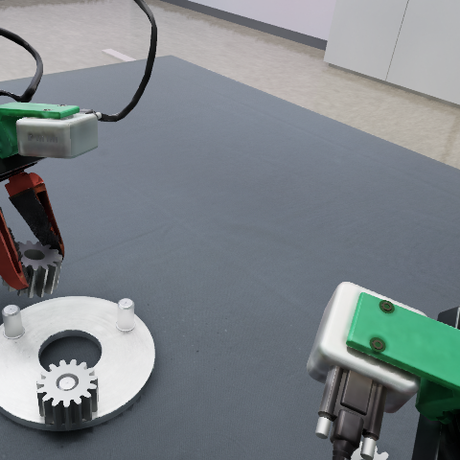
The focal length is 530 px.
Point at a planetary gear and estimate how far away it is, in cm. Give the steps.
Location: (61, 405)
Edges: (67, 365), (67, 430)
Size in pixels = 430 - 365 = 65 px
Actual size ~ 4.4 cm
Distance = focal length * actual size / size in pixels = 530 * 4.4 / 65 = 35.9 cm
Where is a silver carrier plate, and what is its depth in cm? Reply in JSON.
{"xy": [117, 387], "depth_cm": 40.0}
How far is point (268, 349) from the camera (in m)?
0.46
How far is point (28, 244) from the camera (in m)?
0.41
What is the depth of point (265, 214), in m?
0.64
